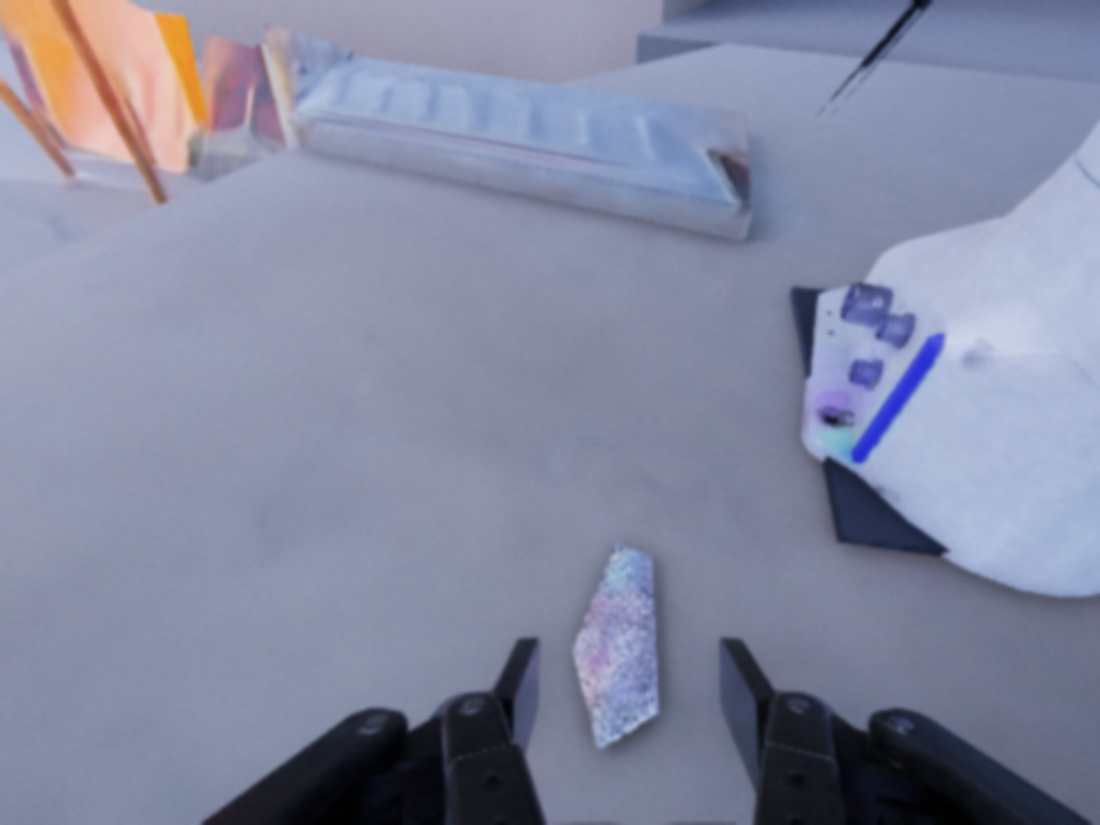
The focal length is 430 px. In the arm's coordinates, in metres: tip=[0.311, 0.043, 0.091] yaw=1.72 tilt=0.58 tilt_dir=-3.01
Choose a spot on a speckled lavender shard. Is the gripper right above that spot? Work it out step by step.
Speckled lavender shard: pixel (606, 663)
Where the gripper would land: (625, 678)
Offset right in the image: about -0.007 m
Offset up in the image: about 0.005 m
Image right, in the arm's axes = (cos(yaw), sin(yaw)) = (cos(1.72), sin(1.72)) = (-0.149, 0.989)
Image up, in the arm's axes = (-sin(yaw), cos(yaw)) = (-0.989, -0.149)
Move = offset right * image right + offset up * image up = -0.007 * (-0.149, 0.989) + 0.005 * (-0.989, -0.149) = (-0.004, -0.008) m
Target = tip + move = (0.311, 0.043) + (-0.004, -0.008) = (0.307, 0.035) m
Distance to move = sqrt((-0.004)^2 + (-0.008)^2) = 0.009 m
Lined up (within 0.02 m)? 0.009 < 0.02, so yes
